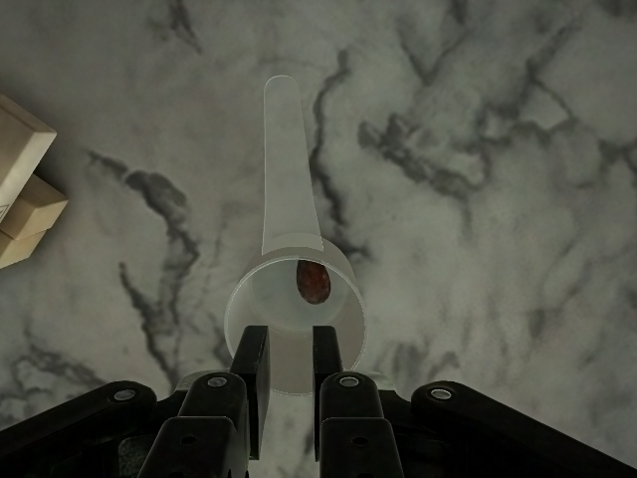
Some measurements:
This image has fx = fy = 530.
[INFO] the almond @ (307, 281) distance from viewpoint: 20.2 cm
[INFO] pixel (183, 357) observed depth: 21.8 cm
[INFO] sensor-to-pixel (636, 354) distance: 22.1 cm
